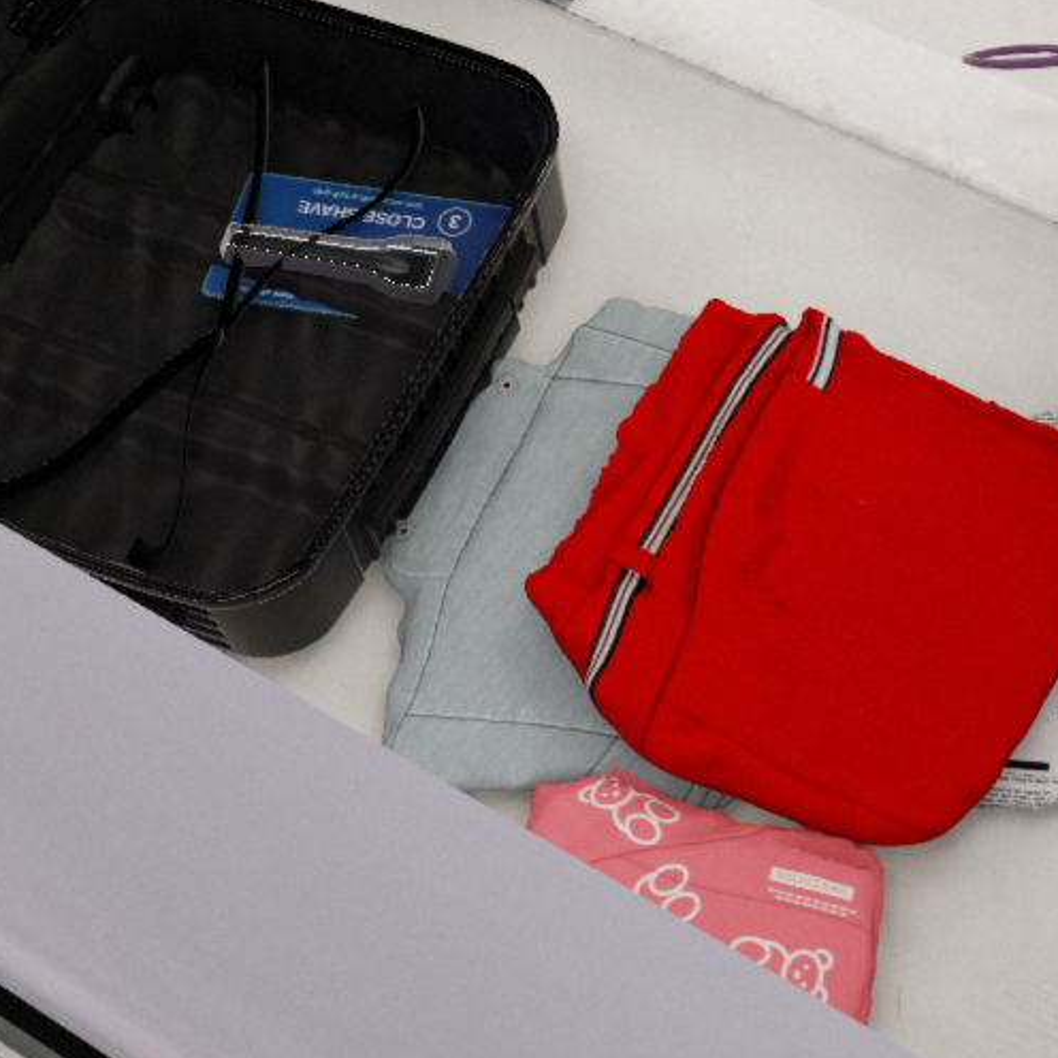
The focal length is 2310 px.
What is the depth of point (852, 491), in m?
1.391
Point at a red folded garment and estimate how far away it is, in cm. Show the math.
Position in the image: (777, 513)
Edges: (601, 468), (1049, 692)
Size in the image = sqrt((1049 - 601)^2 + (692 - 468)^2) = 501 px
Real size ≈ 29.9 cm
Depth = focal length * real size / size in the image = 2310 * 29.9 / 501 = 137.9 cm
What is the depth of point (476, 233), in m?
1.571
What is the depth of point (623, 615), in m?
1.336
